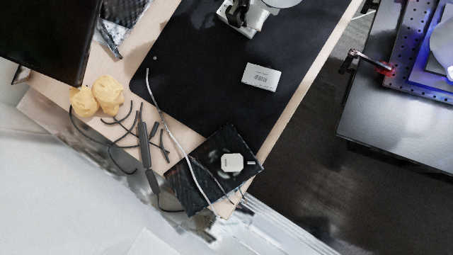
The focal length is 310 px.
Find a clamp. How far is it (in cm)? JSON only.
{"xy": [380, 68], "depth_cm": 76.7}
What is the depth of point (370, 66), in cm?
79.8
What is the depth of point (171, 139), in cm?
82.3
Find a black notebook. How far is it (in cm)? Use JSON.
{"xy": [225, 141], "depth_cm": 77.3}
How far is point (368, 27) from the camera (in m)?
1.525
